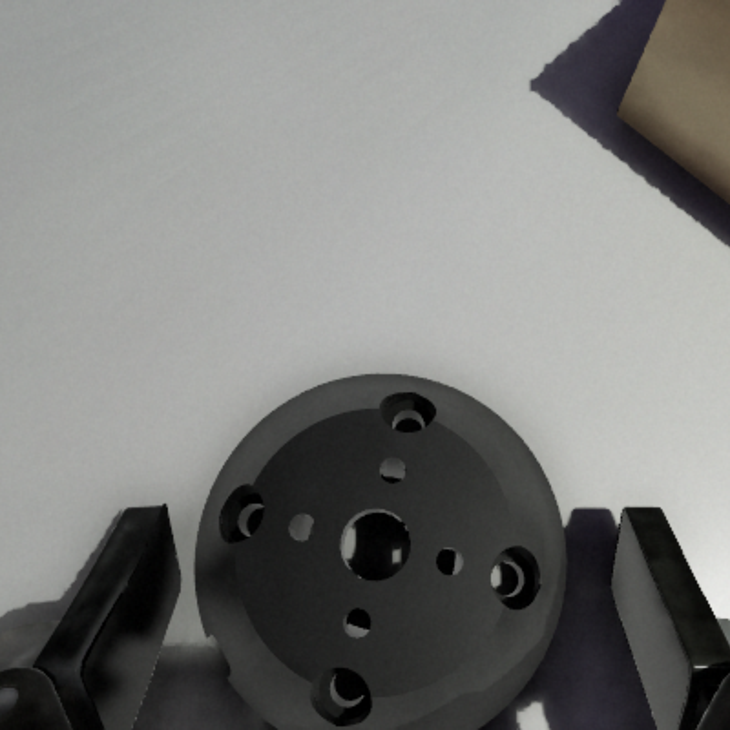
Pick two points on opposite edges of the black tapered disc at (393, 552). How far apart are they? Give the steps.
True size ≈ 7.0 cm
Edges: (195, 552), (565, 552)
Apparent size = 565 - 195 = 370 px
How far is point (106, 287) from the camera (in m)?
0.157
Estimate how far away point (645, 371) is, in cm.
15.2
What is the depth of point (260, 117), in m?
0.171
